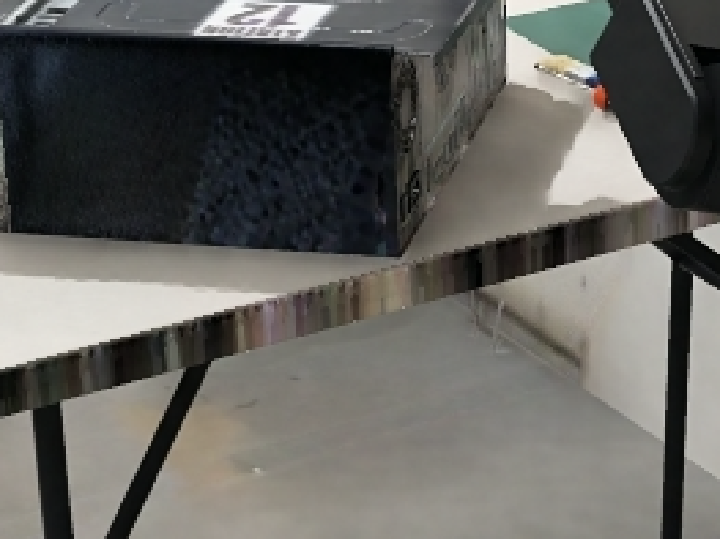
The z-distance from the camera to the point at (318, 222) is 7.3 ft.
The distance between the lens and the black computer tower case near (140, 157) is 7.3 ft.
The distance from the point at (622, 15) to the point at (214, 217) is 1.3 ft.
